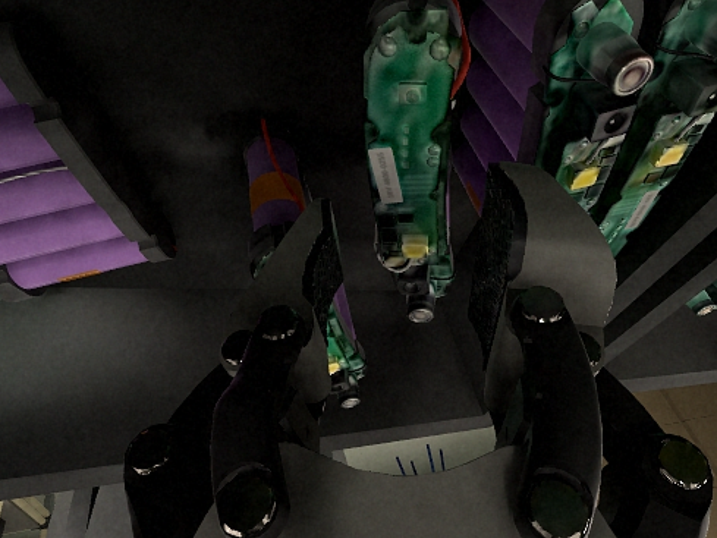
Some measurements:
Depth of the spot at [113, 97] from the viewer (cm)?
About 18.3 centimeters
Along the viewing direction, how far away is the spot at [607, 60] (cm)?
About 10.6 centimeters
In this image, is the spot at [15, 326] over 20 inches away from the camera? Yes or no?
No
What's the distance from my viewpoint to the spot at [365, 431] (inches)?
About 9.9 inches
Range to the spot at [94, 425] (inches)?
About 8.6 inches
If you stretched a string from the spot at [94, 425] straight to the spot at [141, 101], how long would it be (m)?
About 0.151 meters
